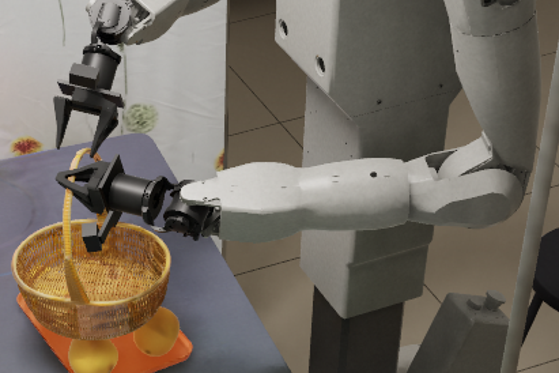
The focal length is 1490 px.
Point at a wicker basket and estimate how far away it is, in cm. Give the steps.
Position in the image: (110, 311)
Edge pixels: (23, 241), (157, 311)
Apparent size = √((157 - 23)² + (311 - 241)²) = 151 px
True size ≈ 26.4 cm
Depth = focal length · true size / apparent size = 1490 · 26.4 / 151 = 260.5 cm
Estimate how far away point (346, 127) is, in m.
2.299
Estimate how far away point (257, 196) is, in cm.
216.1
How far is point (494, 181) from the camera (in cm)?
214.4
